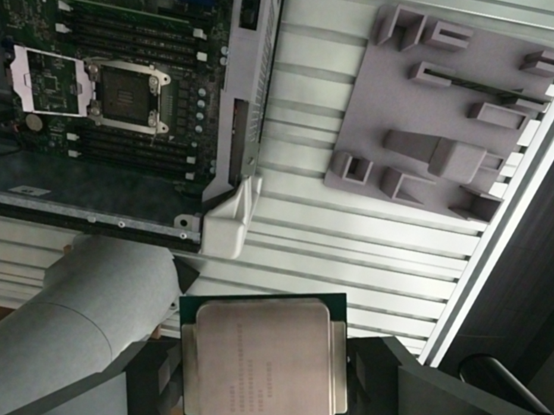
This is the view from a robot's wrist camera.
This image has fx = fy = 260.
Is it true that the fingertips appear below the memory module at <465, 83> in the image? Yes.
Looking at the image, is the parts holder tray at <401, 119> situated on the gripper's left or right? Right, I think.
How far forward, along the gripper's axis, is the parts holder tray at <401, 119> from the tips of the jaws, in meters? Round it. About 0.24m.
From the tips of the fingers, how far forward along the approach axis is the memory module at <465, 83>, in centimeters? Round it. 21cm more.
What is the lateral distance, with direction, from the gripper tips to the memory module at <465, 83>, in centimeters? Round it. 21cm to the right, more or less.
